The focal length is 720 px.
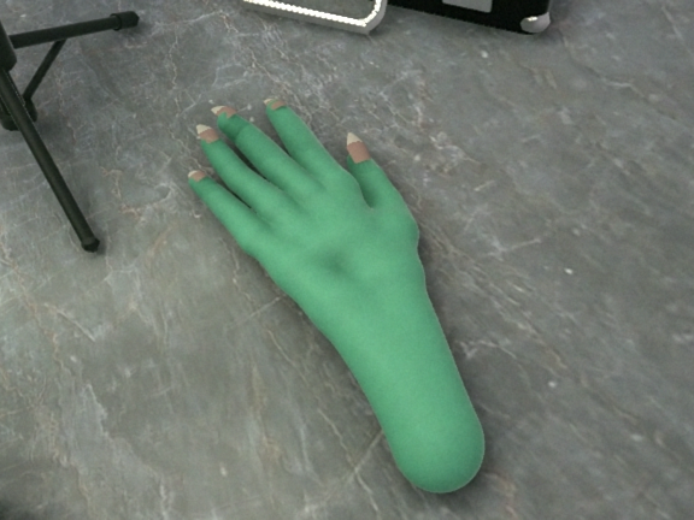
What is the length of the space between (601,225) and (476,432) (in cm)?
15.0

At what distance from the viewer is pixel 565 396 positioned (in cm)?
32.6

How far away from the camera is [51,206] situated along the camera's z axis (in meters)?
0.39

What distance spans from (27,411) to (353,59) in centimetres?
27.9

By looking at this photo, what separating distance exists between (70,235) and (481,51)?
0.27 m

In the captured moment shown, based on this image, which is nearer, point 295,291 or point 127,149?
point 295,291

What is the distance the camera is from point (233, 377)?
13.10 inches

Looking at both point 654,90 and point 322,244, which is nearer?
point 322,244

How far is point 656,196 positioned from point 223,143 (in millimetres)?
234

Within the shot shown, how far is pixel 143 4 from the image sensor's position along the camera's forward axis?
1.613ft

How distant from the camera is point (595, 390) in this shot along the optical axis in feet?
1.08

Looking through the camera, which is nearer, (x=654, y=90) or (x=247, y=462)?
(x=247, y=462)

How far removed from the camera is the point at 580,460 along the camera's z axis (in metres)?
0.31

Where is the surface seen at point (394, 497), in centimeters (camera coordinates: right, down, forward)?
(2.0, 9.9, 30.1)

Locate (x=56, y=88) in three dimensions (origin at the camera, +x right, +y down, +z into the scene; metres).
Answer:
(-0.181, -0.107, 0.445)

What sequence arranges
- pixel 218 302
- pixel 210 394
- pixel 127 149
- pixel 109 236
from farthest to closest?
pixel 127 149 > pixel 109 236 > pixel 218 302 > pixel 210 394

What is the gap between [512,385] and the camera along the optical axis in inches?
12.97

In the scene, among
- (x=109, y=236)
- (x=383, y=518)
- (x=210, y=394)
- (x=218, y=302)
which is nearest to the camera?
(x=383, y=518)

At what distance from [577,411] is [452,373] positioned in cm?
6.4

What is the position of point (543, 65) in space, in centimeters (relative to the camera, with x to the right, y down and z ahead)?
(12.2, -12.0, 45.1)

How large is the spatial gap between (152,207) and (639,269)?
255mm

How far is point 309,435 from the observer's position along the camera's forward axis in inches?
12.47

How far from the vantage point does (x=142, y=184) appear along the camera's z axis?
0.40 meters
